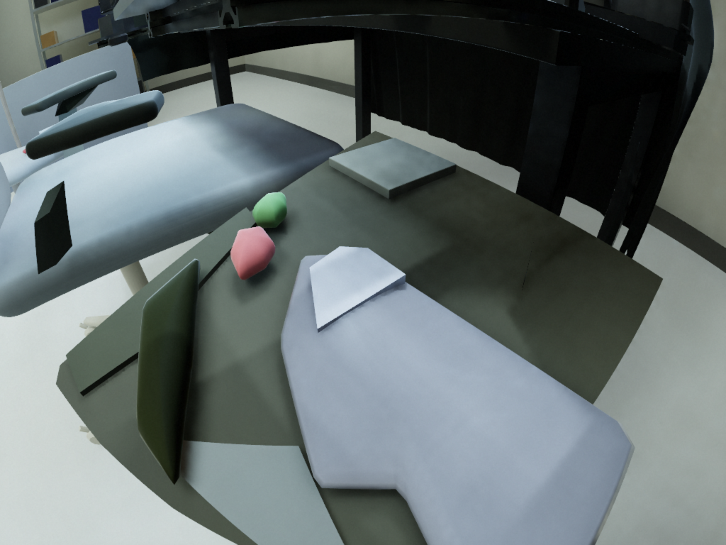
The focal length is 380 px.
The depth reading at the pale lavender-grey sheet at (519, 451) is 16.2 centimeters.
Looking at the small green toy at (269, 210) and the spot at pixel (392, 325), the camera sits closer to the spot at pixel (392, 325).
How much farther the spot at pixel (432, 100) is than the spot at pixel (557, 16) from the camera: 108.4 centimeters.
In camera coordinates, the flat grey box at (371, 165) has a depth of 42.4 centimeters.
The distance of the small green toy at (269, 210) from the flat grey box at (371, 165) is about 15.0 centimeters.
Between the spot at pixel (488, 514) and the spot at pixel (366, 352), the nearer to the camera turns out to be the spot at pixel (488, 514).
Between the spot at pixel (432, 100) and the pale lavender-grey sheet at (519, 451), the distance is 135.2 centimeters.
